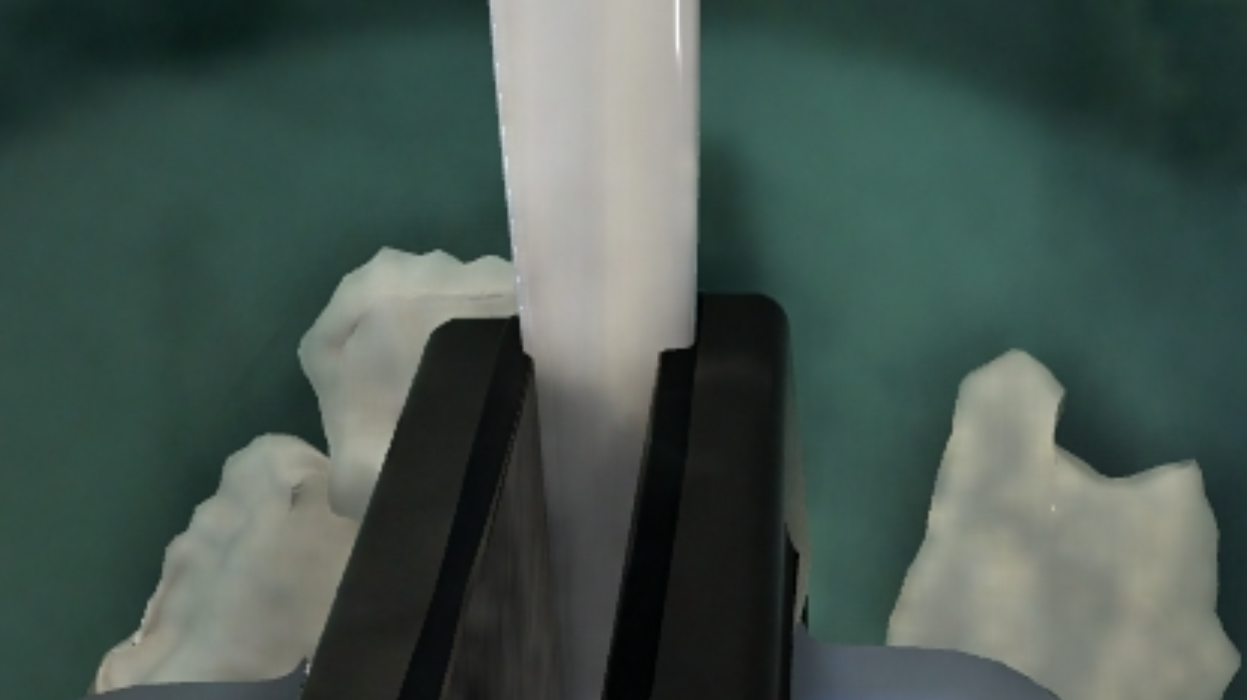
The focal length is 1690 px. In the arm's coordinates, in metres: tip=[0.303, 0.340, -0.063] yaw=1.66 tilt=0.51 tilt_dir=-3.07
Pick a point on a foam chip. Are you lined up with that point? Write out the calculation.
Foam chip: pixel (1005, 533)
Where the gripper would land: (676, 411)
Offset right in the picture ≈ 0.026 m
Offset up in the picture ≈ -0.009 m
Picture right, in the arm's axes = (cos(yaw), sin(yaw)) = (cos(1.66), sin(1.66)) = (-0.089, 0.996)
Picture up, in the arm's axes = (-sin(yaw), cos(yaw)) = (-0.996, -0.089)
Move = offset right * picture right + offset up * picture up = 0.026 * (-0.089, 0.996) + (-0.009) * (-0.996, -0.089) = (0.007, 0.027) m
Target = tip + move = (0.303, 0.340) + (0.007, 0.027) = (0.310, 0.367) m
Distance to move = sqrt(0.007^2 + 0.027^2) = 0.028 m
Lined up (within 0.02 m)? 0.028 >= 0.02, so no
